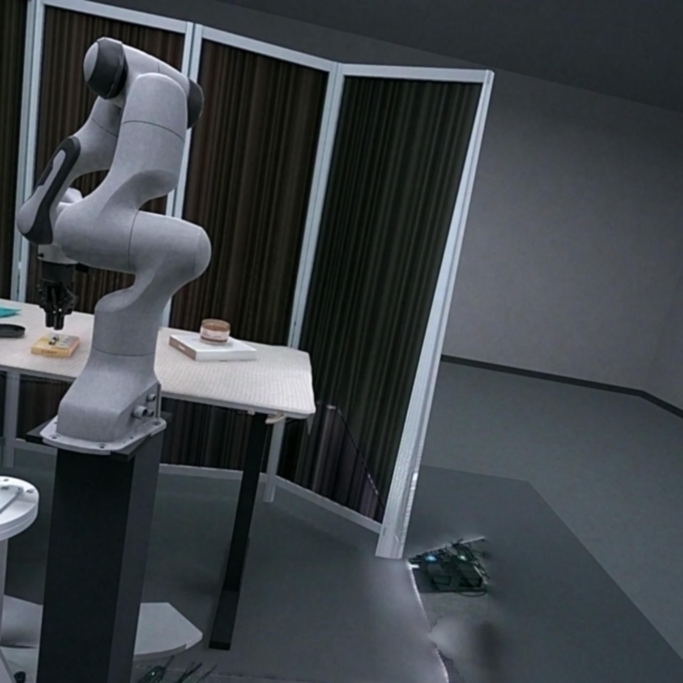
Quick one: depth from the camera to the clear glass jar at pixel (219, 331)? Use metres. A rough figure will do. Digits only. 1.6
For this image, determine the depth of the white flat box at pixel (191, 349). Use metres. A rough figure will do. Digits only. 1.5
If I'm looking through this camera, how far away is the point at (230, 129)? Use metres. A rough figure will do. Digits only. 1.9
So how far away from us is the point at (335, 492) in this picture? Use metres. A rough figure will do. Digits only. 2.1
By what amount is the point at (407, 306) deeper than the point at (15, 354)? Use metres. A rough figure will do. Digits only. 0.6
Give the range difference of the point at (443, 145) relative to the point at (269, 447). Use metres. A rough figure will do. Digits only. -0.4
